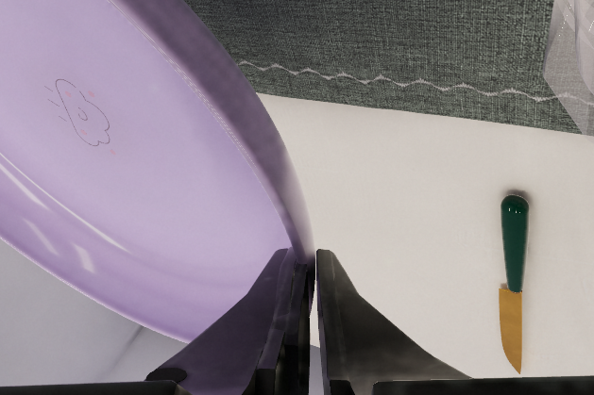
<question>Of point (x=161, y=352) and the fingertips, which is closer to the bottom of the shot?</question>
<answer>Point (x=161, y=352).</answer>
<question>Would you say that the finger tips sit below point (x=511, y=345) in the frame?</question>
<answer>No.</answer>
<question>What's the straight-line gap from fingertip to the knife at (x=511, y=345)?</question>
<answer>12.5 inches.</answer>
